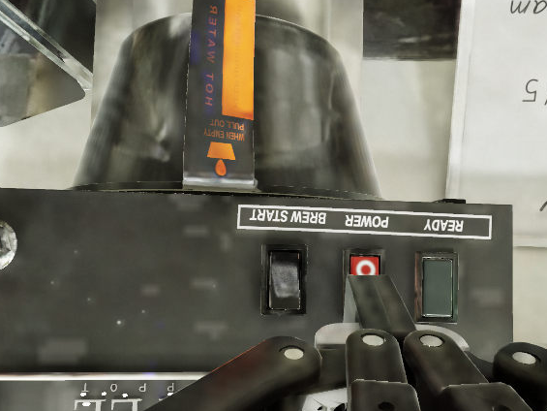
- I want the one farther from the camera, the surface at 111,163 or the surface at 415,277.
= surface at 111,163
- dist the surface at 415,277 to the surface at 111,163 in centimeters? Number only.
= 12.9
- distance from camera to the surface at 62,173 in centimeters? Number only.
= 76.0
- The surface at 287,402 is less than 7cm from camera, true?
= Nope.
- I want the depth gap: how far behind the surface at 17,353 is the surface at 538,316 in centimeters? Number only.
= 52.0
